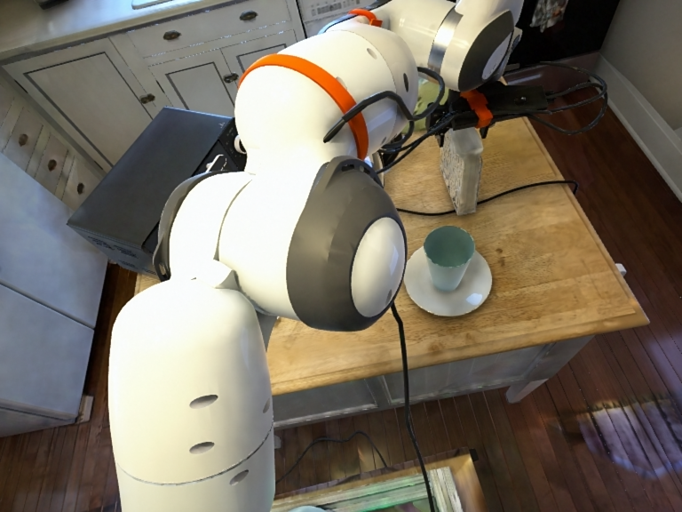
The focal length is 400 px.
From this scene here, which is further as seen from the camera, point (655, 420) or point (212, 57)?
point (212, 57)

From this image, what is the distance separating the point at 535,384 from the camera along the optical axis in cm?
122.9

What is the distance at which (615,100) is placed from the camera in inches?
83.20

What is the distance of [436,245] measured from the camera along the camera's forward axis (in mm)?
767

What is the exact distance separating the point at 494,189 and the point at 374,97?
2.332ft

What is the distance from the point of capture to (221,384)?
0.242 meters

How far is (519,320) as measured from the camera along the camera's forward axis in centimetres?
75.2

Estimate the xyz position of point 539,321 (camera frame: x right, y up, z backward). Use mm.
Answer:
(371, -122, -745)

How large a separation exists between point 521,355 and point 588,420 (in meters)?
0.749

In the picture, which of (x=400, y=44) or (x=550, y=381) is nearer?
(x=400, y=44)

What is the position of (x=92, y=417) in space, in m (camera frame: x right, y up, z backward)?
(-1.095, -0.711, -1.757)

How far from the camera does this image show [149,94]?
199.0cm

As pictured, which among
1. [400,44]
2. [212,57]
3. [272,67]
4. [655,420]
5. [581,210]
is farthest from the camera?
[212,57]

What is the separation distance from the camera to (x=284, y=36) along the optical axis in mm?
1839

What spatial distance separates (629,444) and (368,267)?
5.351 ft

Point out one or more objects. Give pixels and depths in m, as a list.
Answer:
- white napkin holder (457, 162): 0.798 m
- light green cup (445, 242): 0.765 m

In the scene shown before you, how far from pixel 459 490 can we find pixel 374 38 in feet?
2.307

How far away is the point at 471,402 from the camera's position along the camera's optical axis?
1530mm
